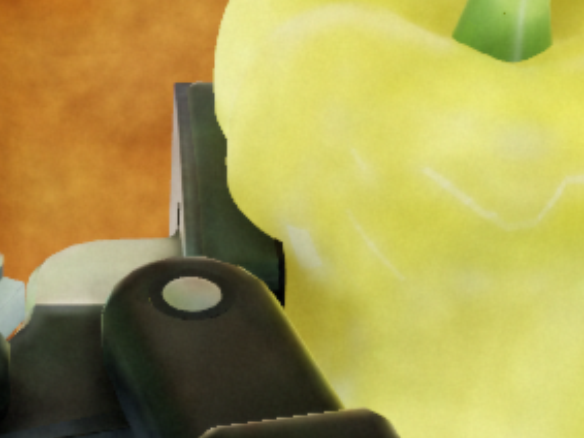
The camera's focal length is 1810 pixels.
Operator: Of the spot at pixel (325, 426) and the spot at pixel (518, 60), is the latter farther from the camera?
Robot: Yep.
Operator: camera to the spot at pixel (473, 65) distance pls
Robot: It's 13.6 cm away.
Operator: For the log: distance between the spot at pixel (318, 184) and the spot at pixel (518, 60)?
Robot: Estimated: 2.2 cm.
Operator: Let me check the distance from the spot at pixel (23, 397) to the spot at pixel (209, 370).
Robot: roughly 1.4 cm
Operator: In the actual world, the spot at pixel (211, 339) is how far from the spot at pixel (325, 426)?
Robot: About 1.8 cm.
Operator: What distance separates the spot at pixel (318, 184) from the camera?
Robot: Somewhere near 13.3 cm.
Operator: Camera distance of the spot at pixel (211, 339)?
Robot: Its depth is about 12.0 cm.
